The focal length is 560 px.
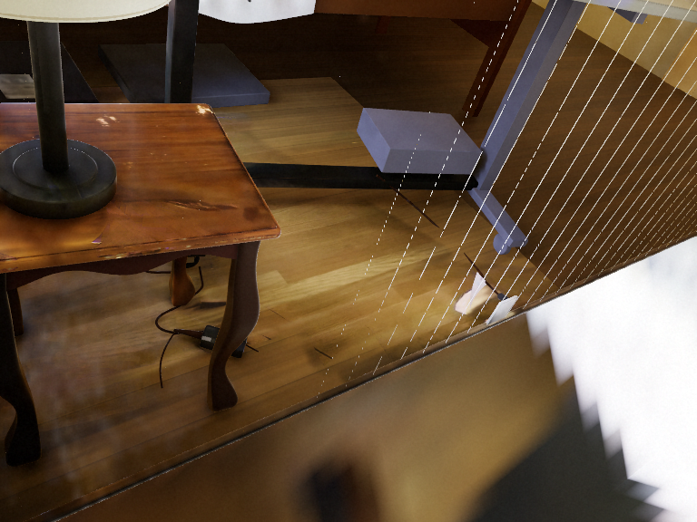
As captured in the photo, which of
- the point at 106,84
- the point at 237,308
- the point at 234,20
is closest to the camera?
the point at 237,308

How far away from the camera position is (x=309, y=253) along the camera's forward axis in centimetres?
159.2

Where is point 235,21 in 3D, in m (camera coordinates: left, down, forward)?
(0.324, -0.688, 1.618)

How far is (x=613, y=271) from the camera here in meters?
1.922

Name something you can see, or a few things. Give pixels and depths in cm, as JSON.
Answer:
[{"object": "bedside table", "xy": [179, 159], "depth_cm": 90.0}]

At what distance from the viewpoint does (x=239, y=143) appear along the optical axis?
1.902 m

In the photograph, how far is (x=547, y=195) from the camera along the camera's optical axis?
7.270 feet

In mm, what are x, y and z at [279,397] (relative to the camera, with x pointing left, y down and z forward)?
(149, 296, 1225)

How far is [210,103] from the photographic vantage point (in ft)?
6.558

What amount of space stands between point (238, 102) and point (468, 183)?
34.81 inches

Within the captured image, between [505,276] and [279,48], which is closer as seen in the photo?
[505,276]

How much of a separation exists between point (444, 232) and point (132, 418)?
111.7 cm

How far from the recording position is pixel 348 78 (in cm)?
251.3

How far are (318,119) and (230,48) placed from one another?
587 millimetres

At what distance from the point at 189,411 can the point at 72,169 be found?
1.884 ft

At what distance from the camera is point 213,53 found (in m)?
2.230

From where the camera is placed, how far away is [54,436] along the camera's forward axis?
103.7 centimetres

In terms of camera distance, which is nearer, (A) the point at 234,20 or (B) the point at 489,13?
(A) the point at 234,20
